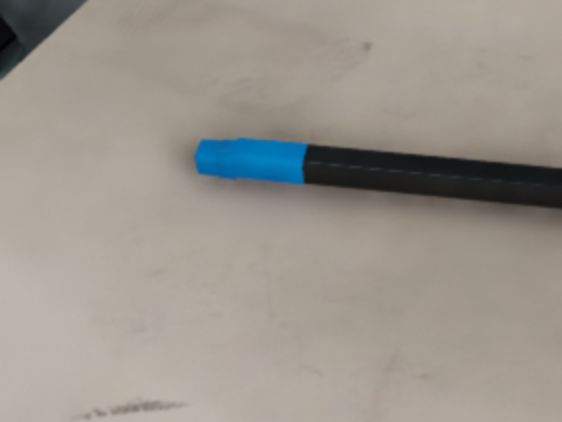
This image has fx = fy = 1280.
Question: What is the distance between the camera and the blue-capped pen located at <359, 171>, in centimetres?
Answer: About 36 cm from the camera.

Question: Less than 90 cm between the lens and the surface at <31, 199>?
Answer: Yes

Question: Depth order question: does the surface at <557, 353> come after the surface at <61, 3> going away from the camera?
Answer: No

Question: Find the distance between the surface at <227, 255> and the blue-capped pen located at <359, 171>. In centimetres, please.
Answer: Around 4 cm, point to point.

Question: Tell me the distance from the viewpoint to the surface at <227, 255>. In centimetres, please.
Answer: 36 cm.

